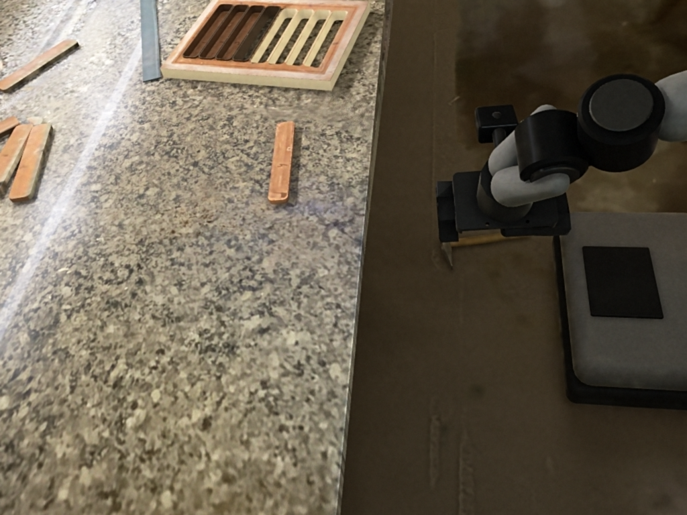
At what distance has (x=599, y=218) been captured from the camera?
1.576 m

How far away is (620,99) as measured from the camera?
499mm

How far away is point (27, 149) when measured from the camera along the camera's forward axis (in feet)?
2.495

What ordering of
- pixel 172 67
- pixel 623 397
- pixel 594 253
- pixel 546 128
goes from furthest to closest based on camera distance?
1. pixel 594 253
2. pixel 623 397
3. pixel 172 67
4. pixel 546 128

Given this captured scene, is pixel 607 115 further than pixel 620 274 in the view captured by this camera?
No

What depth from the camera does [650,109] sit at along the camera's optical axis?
0.489m

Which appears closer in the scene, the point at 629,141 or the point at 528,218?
the point at 629,141

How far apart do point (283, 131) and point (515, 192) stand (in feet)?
0.912

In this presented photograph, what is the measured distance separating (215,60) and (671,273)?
1.146 metres

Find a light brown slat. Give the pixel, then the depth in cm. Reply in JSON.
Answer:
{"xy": [58, 51], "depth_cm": 89.6}

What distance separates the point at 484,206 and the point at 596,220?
3.436 ft

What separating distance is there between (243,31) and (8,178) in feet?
1.170

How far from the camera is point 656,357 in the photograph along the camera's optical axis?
52.09 inches

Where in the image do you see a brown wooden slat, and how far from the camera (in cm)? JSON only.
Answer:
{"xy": [280, 159], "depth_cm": 69.1}

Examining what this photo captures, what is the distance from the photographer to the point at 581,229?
5.124 feet

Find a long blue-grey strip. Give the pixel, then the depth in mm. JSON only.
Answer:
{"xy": [151, 43], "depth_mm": 886}

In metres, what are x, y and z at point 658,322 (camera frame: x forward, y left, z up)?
(1.374, -0.680, -0.140)

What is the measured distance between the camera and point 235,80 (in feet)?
2.625

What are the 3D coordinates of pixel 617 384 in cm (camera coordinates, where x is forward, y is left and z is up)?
(134.8, -58.0, -26.9)

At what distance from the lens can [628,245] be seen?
4.961ft
